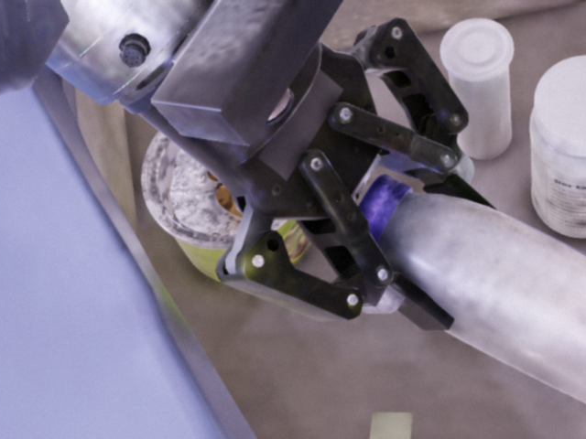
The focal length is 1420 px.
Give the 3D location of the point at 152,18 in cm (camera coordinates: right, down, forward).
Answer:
(-5.3, -7.5, 53.3)

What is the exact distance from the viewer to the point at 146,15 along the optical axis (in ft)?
1.747

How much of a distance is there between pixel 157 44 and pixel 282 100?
0.201 feet

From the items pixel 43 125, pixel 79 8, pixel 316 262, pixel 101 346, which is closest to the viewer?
pixel 79 8

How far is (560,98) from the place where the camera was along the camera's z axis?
64.7 cm

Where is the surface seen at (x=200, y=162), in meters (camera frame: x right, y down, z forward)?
(-0.039, -0.024, 0.590)

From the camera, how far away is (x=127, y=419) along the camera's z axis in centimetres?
57.6

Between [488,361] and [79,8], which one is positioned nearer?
[79,8]

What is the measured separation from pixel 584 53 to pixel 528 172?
0.079m

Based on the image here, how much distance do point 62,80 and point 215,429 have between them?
20.7 centimetres

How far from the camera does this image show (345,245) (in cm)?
60.2

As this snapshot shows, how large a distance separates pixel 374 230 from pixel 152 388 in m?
0.125

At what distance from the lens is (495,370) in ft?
2.274

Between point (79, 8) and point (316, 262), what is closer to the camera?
point (79, 8)

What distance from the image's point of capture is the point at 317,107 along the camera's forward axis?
0.598 meters

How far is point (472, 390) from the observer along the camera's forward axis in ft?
2.266

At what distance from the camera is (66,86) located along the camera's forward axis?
679mm
